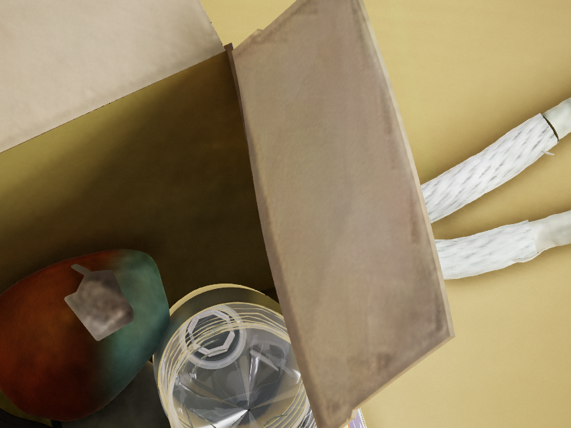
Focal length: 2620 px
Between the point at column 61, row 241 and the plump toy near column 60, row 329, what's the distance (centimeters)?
3.9 centimetres.
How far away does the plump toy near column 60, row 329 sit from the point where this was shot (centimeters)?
106.7 centimetres.
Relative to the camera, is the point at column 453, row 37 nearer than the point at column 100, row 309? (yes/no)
No.
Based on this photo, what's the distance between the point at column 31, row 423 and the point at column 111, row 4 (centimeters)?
20.1 centimetres.
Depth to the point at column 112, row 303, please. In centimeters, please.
105.0 centimetres.
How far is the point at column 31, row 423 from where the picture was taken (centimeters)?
109.3 centimetres.
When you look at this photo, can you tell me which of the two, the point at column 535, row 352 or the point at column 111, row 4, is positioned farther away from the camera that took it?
The point at column 535, row 352.
